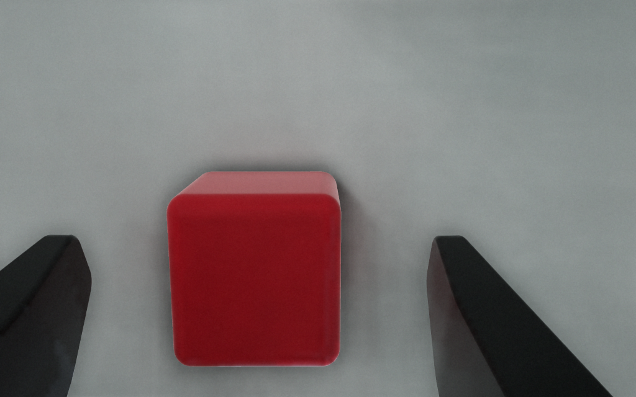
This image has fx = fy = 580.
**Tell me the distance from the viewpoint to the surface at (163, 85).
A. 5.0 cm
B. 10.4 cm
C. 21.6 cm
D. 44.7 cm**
B. 10.4 cm

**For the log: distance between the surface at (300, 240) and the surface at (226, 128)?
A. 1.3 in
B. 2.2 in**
A. 1.3 in

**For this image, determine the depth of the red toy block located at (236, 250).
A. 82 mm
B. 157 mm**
A. 82 mm

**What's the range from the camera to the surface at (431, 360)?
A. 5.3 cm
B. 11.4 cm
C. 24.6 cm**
B. 11.4 cm

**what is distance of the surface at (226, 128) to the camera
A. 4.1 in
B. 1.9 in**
A. 4.1 in

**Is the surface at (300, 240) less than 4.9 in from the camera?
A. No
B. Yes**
B. Yes

